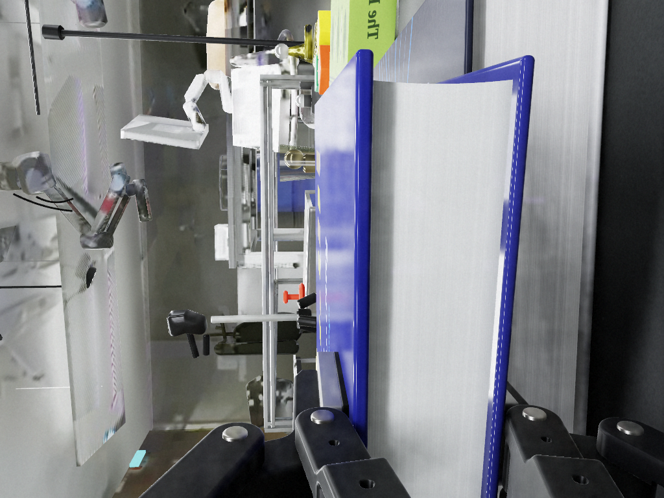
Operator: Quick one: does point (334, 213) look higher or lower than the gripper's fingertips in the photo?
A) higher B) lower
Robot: A) higher
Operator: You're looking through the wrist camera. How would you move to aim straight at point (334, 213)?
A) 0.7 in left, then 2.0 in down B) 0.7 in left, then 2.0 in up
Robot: B) 0.7 in left, then 2.0 in up
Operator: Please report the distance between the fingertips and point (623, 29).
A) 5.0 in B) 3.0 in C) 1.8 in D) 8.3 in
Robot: A) 5.0 in
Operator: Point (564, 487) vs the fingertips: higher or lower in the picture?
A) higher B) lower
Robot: B) lower
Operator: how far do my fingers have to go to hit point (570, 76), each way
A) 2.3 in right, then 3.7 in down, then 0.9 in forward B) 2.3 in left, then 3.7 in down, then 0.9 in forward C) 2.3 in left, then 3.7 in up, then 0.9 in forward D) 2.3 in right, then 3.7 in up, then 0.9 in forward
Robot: D) 2.3 in right, then 3.7 in up, then 0.9 in forward
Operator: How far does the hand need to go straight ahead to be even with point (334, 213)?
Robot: 0.5 in
